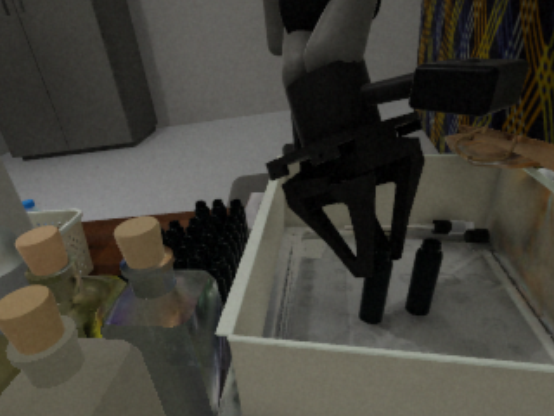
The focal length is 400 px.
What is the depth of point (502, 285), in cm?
35.4
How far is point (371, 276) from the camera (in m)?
0.289
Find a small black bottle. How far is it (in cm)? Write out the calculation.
Pixel: (369, 299)
Endpoints: (368, 323), (383, 246)
Span in the image = sqrt((383 - 368)^2 + (323 - 246)^2) = 78 px
Actual span ≈ 6.4 cm
Depth = focal length * actual span / span in the image = 400 * 6.4 / 78 = 32.8 cm
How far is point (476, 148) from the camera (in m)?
0.363
